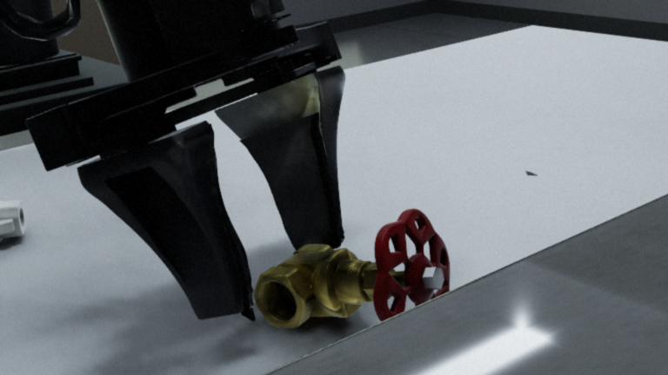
- In three-dimensional space, how far apart are the spot at (517,121) and the brass valve located at (283,299)? [millimeters]
- 294 millimeters
- i need the depth for the brass valve located at (283,299)
[millimeters]
- 381 millimeters
- At what distance from the camera does the spot at (607,343) appear? [millimeters]
- 159 millimeters
- Give an estimate of the distance between the spot at (325,354) and the spot at (607,343). [millimeters]
- 47 millimeters
